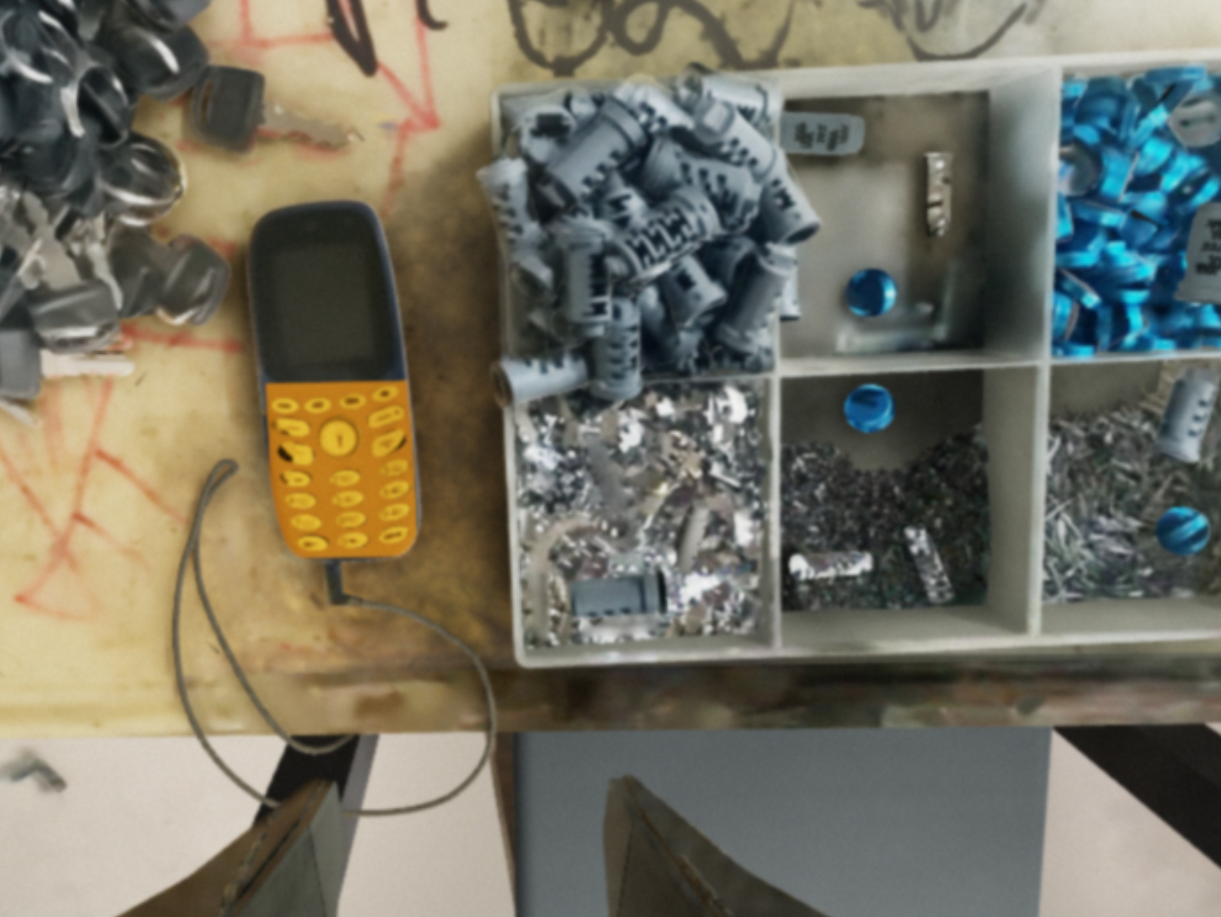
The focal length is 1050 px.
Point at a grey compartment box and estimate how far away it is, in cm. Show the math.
Pixel: (1006, 136)
Edge pixels: (921, 62), (946, 649)
Size in pixels = √((946 − 921)² + (649 − 62)²) = 588 px
Physical size ≈ 18.6 cm
Distance from the camera = focal length × physical size / size in pixels = 1050 × 18.6 / 588 = 33.2 cm
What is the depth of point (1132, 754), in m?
0.773
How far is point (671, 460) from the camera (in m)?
0.340
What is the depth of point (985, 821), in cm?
70.1
